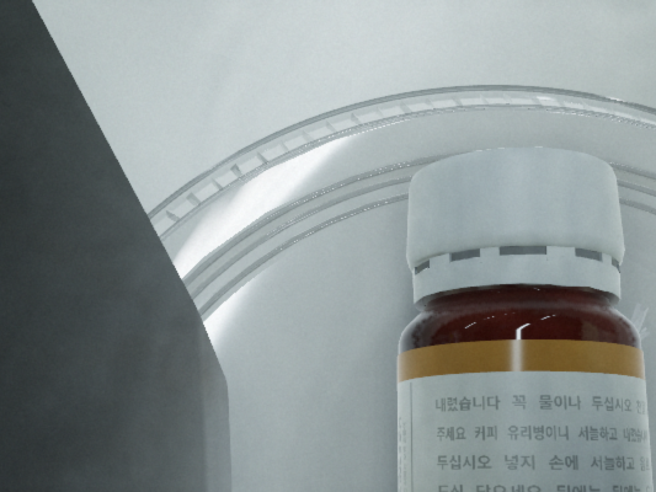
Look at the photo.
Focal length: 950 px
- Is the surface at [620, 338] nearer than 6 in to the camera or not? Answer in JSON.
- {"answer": true}
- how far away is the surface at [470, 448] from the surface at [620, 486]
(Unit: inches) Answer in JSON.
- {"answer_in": 0.5}
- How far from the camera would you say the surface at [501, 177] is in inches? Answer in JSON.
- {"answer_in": 3.5}
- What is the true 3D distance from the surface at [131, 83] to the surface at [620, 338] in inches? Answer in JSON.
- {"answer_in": 2.7}
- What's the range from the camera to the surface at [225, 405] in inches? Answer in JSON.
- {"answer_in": 3.2}
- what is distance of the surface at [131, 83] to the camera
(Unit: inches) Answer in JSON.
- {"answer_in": 4.7}
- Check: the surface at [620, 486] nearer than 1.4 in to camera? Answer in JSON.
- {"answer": false}
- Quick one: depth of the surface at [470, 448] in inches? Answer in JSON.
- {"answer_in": 3.3}
